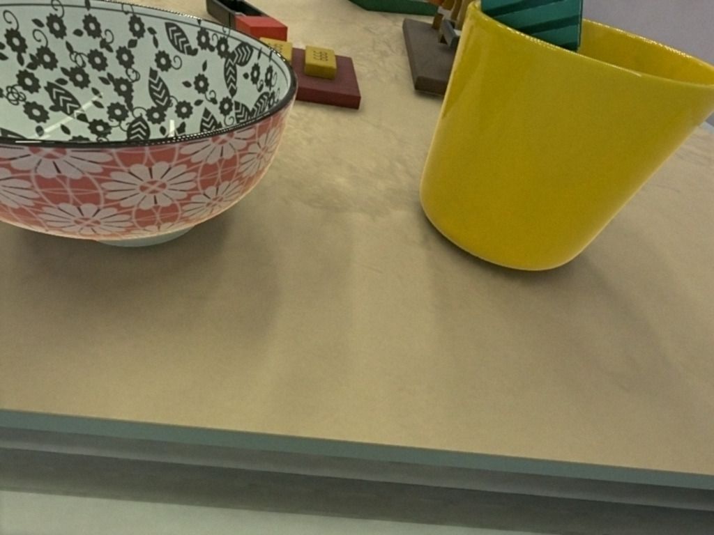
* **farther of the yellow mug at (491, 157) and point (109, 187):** The yellow mug at (491, 157).
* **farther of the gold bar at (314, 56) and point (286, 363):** The gold bar at (314, 56).
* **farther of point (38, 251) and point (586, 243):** Point (586, 243).
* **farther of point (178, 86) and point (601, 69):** Point (178, 86).
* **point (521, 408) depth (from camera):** 5.0 inches.
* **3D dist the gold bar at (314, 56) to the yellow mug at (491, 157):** 7.8 inches.
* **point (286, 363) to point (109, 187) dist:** 2.7 inches.
